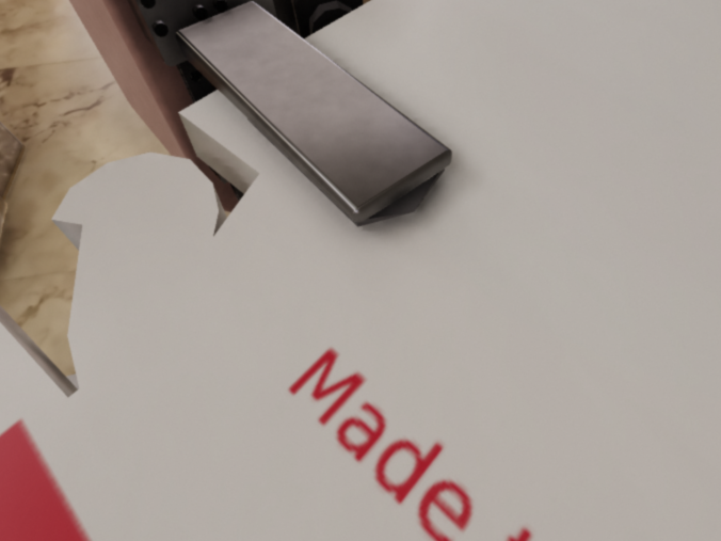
farther from camera (point (x=141, y=35) vs point (x=2, y=176)) ... point (x=2, y=176)
point (x=318, y=383) camera range (millimetres) ... 82
est. distance point (x=435, y=393) to point (x=318, y=383) (millimetres) ... 19
est. distance point (x=357, y=13) to point (x=2, y=176) (millimetres) ... 1723
point (x=244, y=162) distance from point (x=230, y=383) (millimetres) ... 53
point (x=244, y=162) depth (from camera) (millimetres) ... 111
farther from camera (point (x=230, y=383) vs point (x=357, y=13)) ... point (x=357, y=13)
point (x=435, y=393) z distance from camera (millimetres) ... 79
